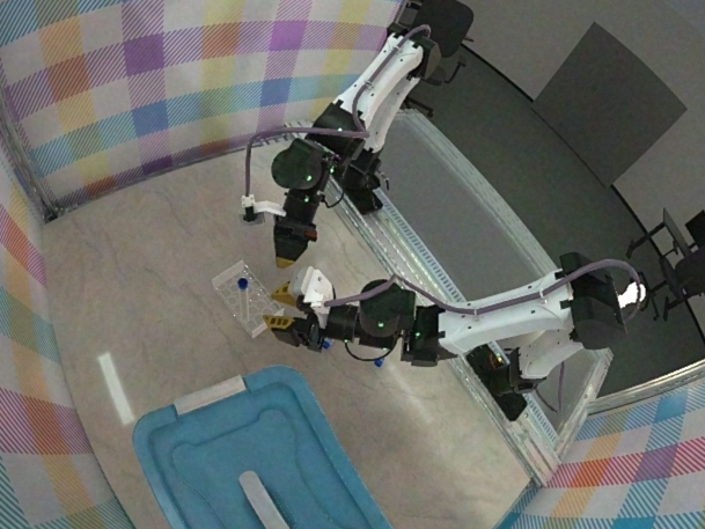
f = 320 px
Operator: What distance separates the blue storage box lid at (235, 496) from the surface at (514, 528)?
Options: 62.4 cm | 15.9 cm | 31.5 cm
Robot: 62.4 cm
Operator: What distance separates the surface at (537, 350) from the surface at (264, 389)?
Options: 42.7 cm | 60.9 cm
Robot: 42.7 cm
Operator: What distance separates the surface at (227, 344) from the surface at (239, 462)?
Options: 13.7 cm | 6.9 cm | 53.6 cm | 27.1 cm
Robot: 27.1 cm
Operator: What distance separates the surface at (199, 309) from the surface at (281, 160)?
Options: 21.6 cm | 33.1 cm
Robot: 33.1 cm
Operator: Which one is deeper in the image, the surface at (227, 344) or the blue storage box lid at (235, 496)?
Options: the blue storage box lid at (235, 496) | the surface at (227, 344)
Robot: the surface at (227, 344)
